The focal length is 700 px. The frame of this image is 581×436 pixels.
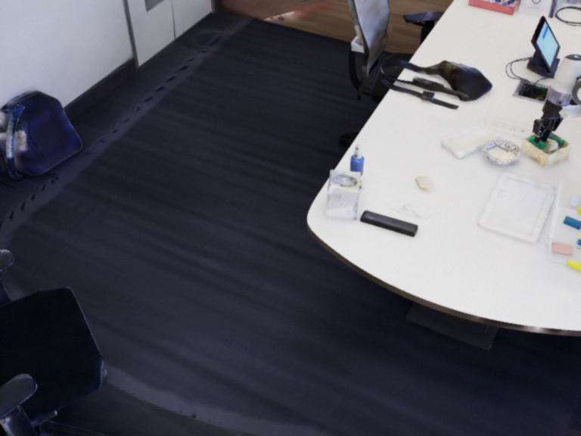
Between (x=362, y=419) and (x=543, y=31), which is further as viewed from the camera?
(x=543, y=31)

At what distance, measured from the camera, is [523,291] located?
7.376 ft

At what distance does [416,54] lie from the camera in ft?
11.050

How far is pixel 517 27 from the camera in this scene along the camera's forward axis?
3560mm

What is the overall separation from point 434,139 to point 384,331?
2.838ft

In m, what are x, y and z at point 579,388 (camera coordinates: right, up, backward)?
(1.179, -0.697, -2.853)

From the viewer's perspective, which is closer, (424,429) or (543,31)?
(424,429)

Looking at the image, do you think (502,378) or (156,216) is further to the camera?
(156,216)

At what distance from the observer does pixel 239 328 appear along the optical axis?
309.3cm

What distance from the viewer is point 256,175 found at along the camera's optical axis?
3882 mm

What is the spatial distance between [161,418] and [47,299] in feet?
2.201

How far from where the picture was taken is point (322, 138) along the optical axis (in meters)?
4.135

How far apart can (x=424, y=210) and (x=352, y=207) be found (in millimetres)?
276

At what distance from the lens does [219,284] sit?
3.282 meters

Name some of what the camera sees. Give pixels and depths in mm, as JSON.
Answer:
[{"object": "tissue box", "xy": [346, 185], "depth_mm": 2449}, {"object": "white rectangular lid", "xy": [514, 210], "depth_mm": 2529}, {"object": "white rectangular slab", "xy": [476, 139], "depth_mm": 2822}, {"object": "small box", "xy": [560, 154], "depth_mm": 2714}, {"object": "black bag", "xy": [462, 75], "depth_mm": 3089}]

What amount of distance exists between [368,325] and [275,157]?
4.251ft

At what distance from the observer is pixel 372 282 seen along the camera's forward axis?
10.784 ft

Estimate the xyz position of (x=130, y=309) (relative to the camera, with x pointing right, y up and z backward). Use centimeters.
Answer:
(-72.7, -41.8, -317.3)
